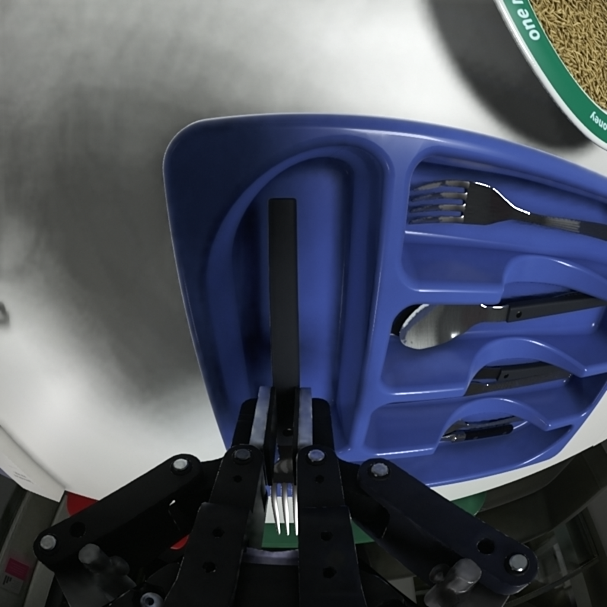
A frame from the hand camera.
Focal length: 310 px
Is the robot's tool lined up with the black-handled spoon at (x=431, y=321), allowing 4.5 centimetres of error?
No
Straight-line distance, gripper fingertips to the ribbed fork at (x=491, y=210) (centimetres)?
15.3 centimetres
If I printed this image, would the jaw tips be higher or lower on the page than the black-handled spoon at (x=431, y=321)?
Lower
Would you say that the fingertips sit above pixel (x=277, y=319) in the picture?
No
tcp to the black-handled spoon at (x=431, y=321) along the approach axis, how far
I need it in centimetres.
6.1 centimetres
